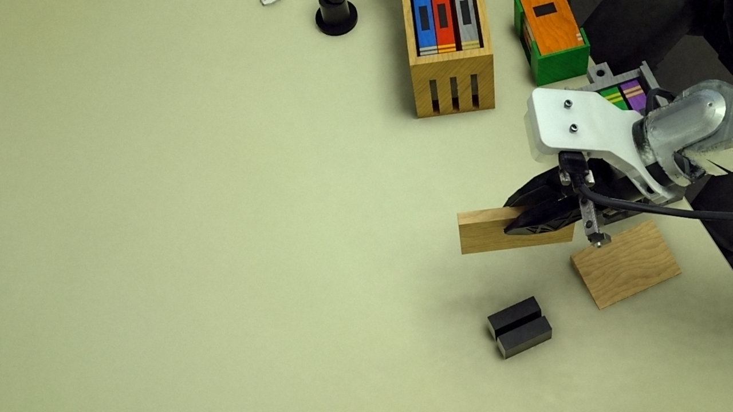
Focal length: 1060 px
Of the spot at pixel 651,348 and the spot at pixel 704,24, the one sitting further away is the spot at pixel 704,24.
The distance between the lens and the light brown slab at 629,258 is 924 millimeters.
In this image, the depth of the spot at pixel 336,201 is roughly 997 millimeters.
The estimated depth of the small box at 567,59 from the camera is 999 millimeters.
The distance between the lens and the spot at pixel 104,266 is 996 millimeters.
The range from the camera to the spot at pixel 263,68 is 1081 millimeters.
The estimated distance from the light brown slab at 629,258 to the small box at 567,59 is 202 millimeters.
